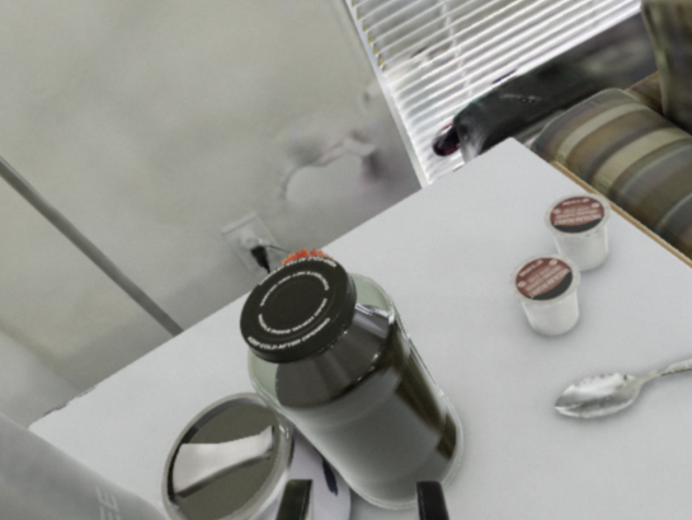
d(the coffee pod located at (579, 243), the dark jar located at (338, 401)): 246 mm
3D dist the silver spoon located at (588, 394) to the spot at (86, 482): 318 mm
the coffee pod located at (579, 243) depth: 430 mm
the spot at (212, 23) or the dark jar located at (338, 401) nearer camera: The dark jar located at (338, 401)
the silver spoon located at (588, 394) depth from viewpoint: 382 mm
